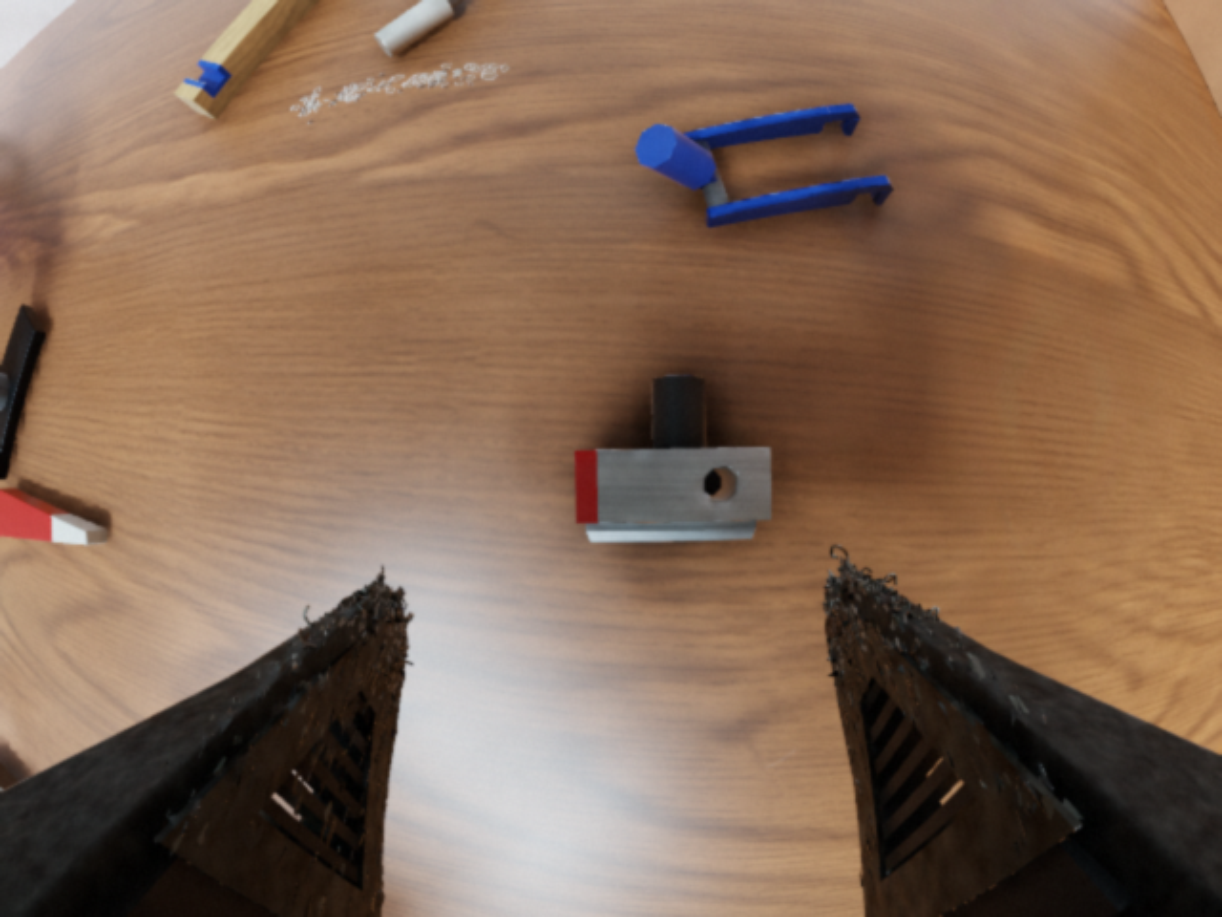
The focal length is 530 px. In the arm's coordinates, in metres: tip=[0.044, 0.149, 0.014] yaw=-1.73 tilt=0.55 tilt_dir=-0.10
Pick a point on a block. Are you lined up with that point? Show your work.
Block: at (629, 493)
Spot straight below the gripper: (624, 551)
Error right in the picture ≈ 0.002 m
Error up in the picture ≈ 0.019 m
Picture right, in the arm's axes = (cos(yaw), sin(yaw)) = (cos(-1.73), sin(-1.73)) = (-0.159, -0.987)
Picture up, in the arm's axes = (-sin(yaw), cos(yaw)) = (0.987, -0.159)
Move = error right * picture right + error up * picture up = 0.002 * (-0.159, -0.987) + 0.019 * (0.987, -0.159) = (0.018, -0.005) m
Target = tip + move = (0.044, 0.149) + (0.018, -0.005) = (0.062, 0.144) m
Length of the move = sqrt(0.018^2 + (-0.005)^2) = 0.019 m
Lined up (within 0.02 m)? 0.019 < 0.02, so yes
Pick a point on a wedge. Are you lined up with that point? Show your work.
Wedge: at (21, 520)
Spot straight below the gripper: (624, 551)
Error right in the picture ≈ -0.322 m
Error up in the picture ≈ 0.005 m
Picture right, in the arm's axes = (cos(yaw), sin(yaw)) = (cos(-1.73), sin(-1.73)) = (-0.159, -0.987)
Picture up, in the arm's axes = (-sin(yaw), cos(yaw)) = (0.987, -0.159)
Move = error right * picture right + error up * picture up = -0.322 * (-0.159, -0.987) + 0.005 * (0.987, -0.159) = (0.056, 0.317) m
Target = tip + move = (0.044, 0.149) + (0.056, 0.317) = (0.100, 0.466) m
Length of the move = sqrt(0.056^2 + 0.317^2) = 0.322 m
Lined up (within 0.02 m)? 0.322 >= 0.02, so no
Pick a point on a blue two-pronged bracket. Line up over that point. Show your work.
Blue two-pronged bracket: at (655, 149)
Spot straight below the gripper: (624, 551)
Error right in the picture ≈ 0.013 m
Error up in the picture ≈ 0.109 m
Picture right, in the arm's axes = (cos(yaw), sin(yaw)) = (cos(-1.73), sin(-1.73)) = (-0.159, -0.987)
Picture up, in the arm's axes = (-sin(yaw), cos(yaw)) = (0.987, -0.159)
Move = error right * picture right + error up * picture up = 0.013 * (-0.159, -0.987) + 0.109 * (0.987, -0.159) = (0.106, -0.030) m
Target = tip + move = (0.044, 0.149) + (0.106, -0.030) = (0.150, 0.119) m
Length of the move = sqrt(0.106^2 + (-0.030)^2) = 0.110 m
Lined up already (within 0.02 m)? 0.110 >= 0.02, so no
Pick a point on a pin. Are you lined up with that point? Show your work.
Pin: at (432, 12)
Spot straight below the gripper: (624, 551)
Error right in the picture ≈ -0.068 m
Error up in the picture ≈ 0.208 m
Picture right, in the arm's axes = (cos(yaw), sin(yaw)) = (cos(-1.73), sin(-1.73)) = (-0.159, -0.987)
Picture up, in the arm's axes = (-sin(yaw), cos(yaw)) = (0.987, -0.159)
Move = error right * picture right + error up * picture up = -0.068 * (-0.159, -0.987) + 0.208 * (0.987, -0.159) = (0.216, 0.034) m
Target = tip + move = (0.044, 0.149) + (0.216, 0.034) = (0.260, 0.183) m
Length of the move = sqrt(0.216^2 + 0.034^2) = 0.219 m
Lined up (within 0.02 m)? 0.219 >= 0.02, so no
